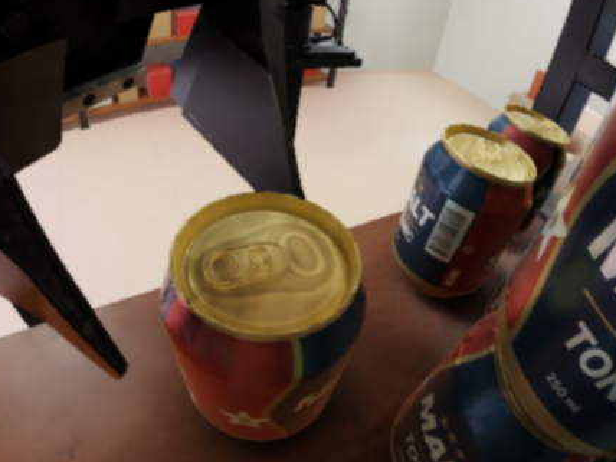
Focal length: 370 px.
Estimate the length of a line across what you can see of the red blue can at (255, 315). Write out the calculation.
True size ≈ 5.8 cm
Opposite edges: (162, 315), (365, 315)
Size in the image = 365 − 162 = 203 px
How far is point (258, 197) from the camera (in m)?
0.122
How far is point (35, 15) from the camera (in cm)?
7.7
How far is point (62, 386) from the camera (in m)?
0.144
